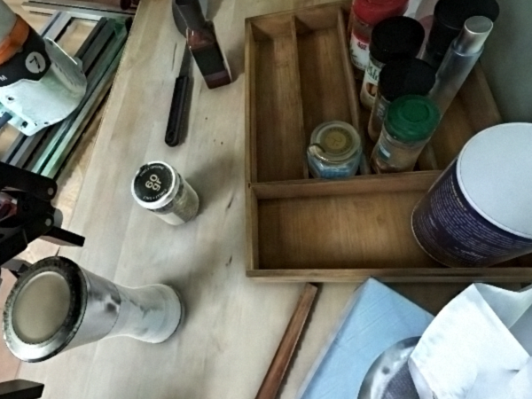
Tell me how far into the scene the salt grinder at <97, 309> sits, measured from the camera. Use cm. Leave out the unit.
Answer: 23.6
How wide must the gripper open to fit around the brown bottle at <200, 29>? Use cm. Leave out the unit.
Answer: 4.2
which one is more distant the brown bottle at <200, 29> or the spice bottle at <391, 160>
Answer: brown bottle
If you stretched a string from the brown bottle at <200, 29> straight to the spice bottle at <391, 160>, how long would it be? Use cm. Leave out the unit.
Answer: 27.0
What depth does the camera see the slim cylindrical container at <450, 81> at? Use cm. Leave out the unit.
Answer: 31.4
